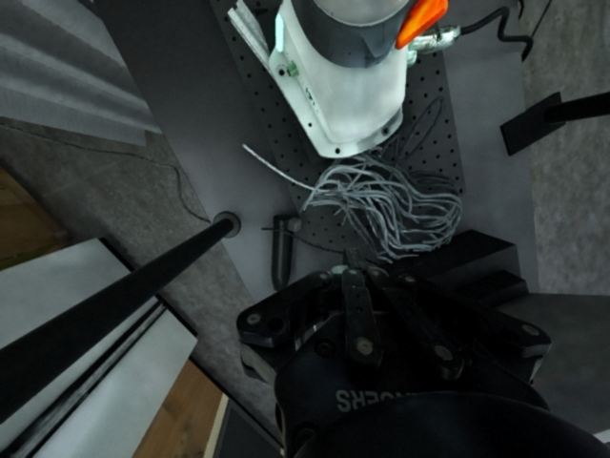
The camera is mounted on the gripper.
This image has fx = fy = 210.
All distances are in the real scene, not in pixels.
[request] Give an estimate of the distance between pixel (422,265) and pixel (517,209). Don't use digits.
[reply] twenty-four centimetres
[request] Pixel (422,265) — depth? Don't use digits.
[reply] thirty-nine centimetres
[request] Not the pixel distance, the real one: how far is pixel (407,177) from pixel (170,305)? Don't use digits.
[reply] one hundred sixty-one centimetres
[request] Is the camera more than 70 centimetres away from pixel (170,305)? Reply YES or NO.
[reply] YES
